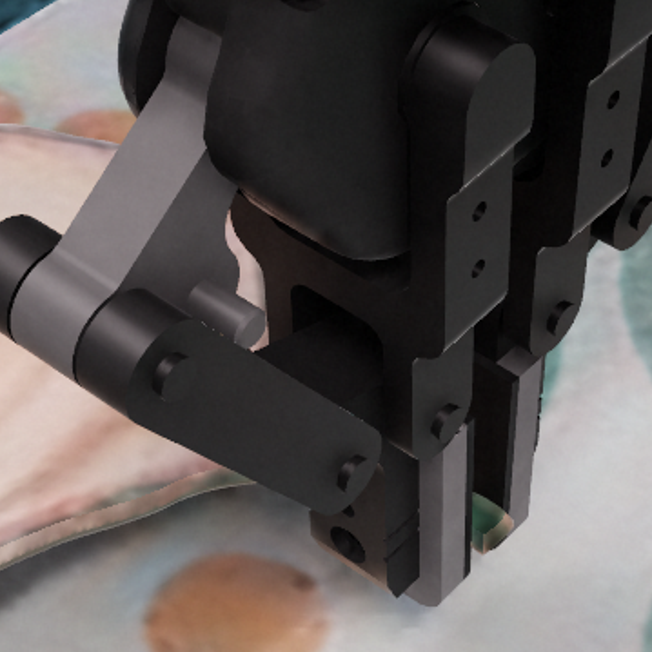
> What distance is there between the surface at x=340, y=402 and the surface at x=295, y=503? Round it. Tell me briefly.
About 10 cm.
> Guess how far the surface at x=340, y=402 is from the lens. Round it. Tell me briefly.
Its depth is about 25 cm.
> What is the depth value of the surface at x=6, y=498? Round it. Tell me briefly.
Around 31 cm.
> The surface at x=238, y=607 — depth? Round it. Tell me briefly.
It's roughly 33 cm from the lens.
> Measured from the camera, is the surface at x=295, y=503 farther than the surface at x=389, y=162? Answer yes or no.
Yes.
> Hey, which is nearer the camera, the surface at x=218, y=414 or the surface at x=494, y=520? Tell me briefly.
The surface at x=218, y=414 is nearer the lens.
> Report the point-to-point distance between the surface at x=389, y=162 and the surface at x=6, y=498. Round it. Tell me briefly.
It comes to 10 cm.
